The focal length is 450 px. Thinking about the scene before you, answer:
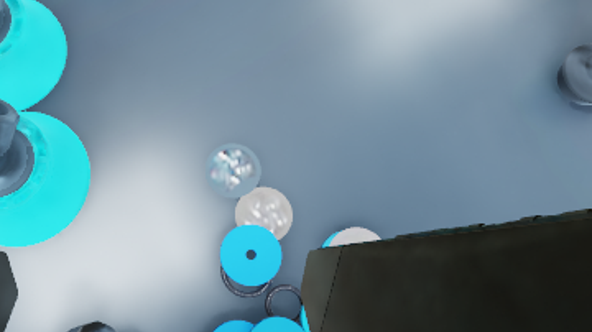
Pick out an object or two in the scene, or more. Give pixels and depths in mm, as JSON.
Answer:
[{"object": "dark grey bent fitting", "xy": [591, 64], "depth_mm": 241}]

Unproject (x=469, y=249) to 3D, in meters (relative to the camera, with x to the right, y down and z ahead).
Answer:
(0.014, 0.008, 0.044)

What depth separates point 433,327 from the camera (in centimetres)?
4.9

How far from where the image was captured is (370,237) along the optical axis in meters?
0.205

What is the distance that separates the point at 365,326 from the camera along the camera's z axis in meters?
0.063

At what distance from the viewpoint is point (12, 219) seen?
160 millimetres

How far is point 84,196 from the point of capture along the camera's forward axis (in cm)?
18.3

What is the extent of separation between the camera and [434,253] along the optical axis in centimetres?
4.9

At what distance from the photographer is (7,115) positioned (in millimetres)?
138

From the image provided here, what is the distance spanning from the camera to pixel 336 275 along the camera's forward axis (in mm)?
73
